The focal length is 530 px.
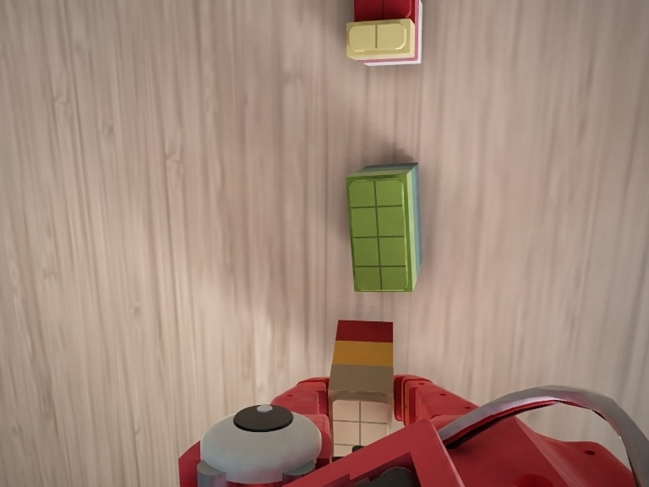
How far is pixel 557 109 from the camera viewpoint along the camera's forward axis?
0.474 ft

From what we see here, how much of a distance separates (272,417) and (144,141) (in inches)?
5.28

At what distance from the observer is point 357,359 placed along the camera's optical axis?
136mm

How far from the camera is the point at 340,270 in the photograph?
173 millimetres

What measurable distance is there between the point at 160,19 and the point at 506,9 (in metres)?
0.105

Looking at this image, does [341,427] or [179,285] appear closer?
[341,427]

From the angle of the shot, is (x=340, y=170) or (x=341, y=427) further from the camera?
(x=340, y=170)

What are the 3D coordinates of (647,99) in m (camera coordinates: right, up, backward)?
(0.085, 0.038, -0.138)

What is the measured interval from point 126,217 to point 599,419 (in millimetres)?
171

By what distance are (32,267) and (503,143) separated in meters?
0.179

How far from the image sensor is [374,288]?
0.138m

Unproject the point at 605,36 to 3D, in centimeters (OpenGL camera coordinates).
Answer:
(7.3, 5.4, -13.7)

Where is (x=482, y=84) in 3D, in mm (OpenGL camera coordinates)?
(44, 45, -148)

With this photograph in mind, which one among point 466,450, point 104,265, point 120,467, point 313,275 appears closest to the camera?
point 466,450

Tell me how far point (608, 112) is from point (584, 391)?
4.65 inches

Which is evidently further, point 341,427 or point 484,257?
point 484,257

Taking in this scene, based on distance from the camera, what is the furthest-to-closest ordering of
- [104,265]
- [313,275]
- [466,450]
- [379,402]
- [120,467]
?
[120,467], [104,265], [313,275], [379,402], [466,450]

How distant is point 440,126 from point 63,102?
0.130m

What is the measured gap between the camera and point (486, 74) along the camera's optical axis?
0.147m

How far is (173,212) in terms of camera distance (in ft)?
0.603

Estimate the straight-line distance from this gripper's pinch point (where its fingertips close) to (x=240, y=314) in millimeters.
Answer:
52

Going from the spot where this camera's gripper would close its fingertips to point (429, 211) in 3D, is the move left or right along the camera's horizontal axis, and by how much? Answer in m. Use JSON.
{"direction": "right", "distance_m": 0.026}

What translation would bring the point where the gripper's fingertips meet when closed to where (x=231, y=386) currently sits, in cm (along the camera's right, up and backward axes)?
(-4.0, -1.1, -4.1)

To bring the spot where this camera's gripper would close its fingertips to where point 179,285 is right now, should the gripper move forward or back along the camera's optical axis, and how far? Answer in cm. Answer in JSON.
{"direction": "forward", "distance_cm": 3.7}

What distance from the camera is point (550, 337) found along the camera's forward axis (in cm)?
16.0

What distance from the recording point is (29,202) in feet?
0.653

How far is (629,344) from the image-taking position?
154 millimetres
